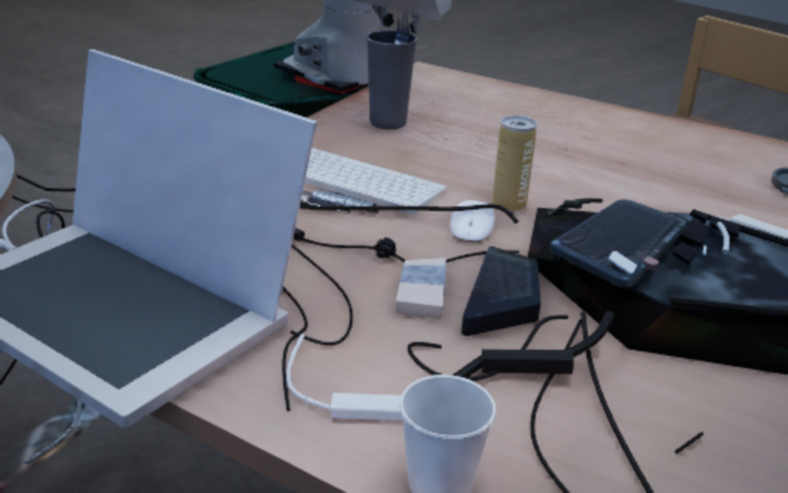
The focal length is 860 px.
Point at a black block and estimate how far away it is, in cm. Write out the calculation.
Pixel: (511, 298)
Opposite edges: (472, 288), (539, 309)
Size in pixels = sqrt((539 - 472)**2 + (309 - 288)**2) = 70 px
Physical size ~ 8.3 cm
Depth = focal length * physical size / size in pixels = 860 * 8.3 / 70 = 102.0 cm
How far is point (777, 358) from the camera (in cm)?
95.7
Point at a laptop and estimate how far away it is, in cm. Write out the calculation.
Pixel: (191, 179)
Opposite edges: (103, 415), (209, 86)
Size in pixels = sqrt((209 - 103)**2 + (415 - 86)**2) = 346 px
Physical size ~ 36.9 cm
Depth = focal length * physical size / size in pixels = 860 * 36.9 / 346 = 91.7 cm
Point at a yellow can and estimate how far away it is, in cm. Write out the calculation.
Pixel: (519, 151)
Opposite edges: (495, 160), (532, 165)
Size in pixels = sqrt((532 - 495)**2 + (165 - 160)**2) = 37 px
Physical size ~ 5.3 cm
Depth = focal length * physical size / size in pixels = 860 * 5.3 / 37 = 123.2 cm
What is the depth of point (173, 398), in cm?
87.3
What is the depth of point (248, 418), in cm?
85.5
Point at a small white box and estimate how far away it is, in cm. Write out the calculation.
Pixel: (424, 290)
Opposite edges: (400, 284), (444, 288)
Size in pixels = sqrt((444 - 400)**2 + (288 - 284)**2) = 44 px
Physical size ~ 5.4 cm
Depth = focal length * physical size / size in pixels = 860 * 5.4 / 44 = 105.5 cm
